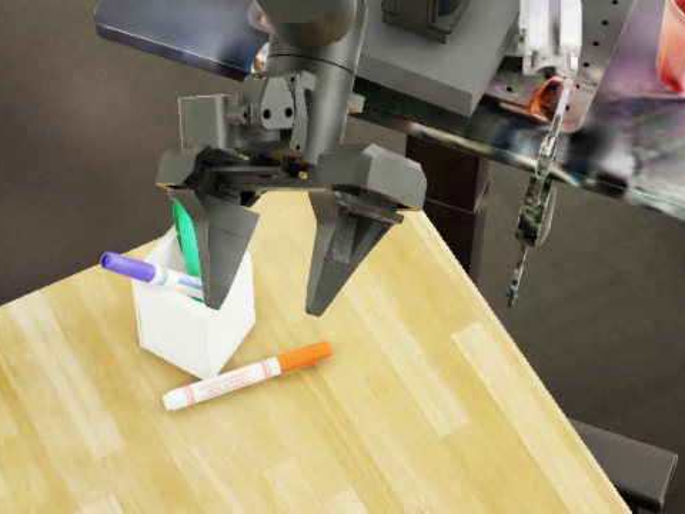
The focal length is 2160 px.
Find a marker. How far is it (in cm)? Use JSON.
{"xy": [216, 387], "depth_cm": 166.5}
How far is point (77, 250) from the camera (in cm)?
267.6
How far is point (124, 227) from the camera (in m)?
2.695
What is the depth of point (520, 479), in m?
1.634
